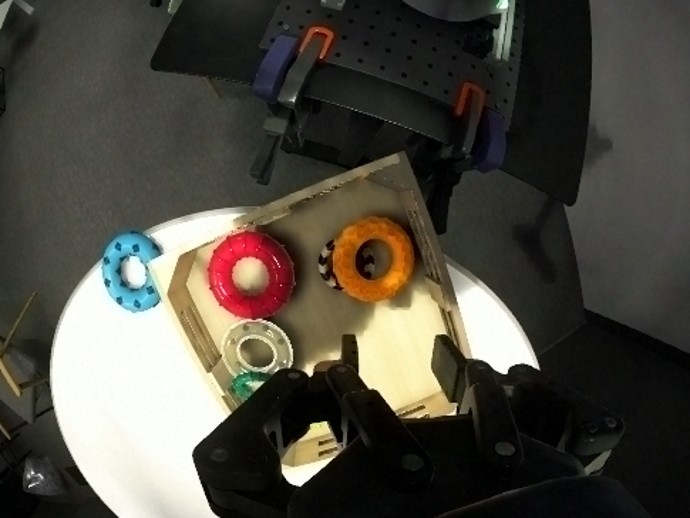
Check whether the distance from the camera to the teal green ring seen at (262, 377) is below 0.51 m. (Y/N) Y
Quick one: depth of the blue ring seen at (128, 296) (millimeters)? The distance between the lens and the blue ring seen at (128, 296) is 306 mm.
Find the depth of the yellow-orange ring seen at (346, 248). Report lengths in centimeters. Measured from the camera, the yellow-orange ring seen at (346, 248) is 30.1 cm away.
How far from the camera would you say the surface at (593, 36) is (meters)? The range from the camera to the surface at (593, 36) is 0.727 m.
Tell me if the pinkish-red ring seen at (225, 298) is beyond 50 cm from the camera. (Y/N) N
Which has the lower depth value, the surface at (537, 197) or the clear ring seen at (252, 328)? Between the surface at (537, 197) and the clear ring seen at (252, 328), the one closer to the camera is the clear ring seen at (252, 328).
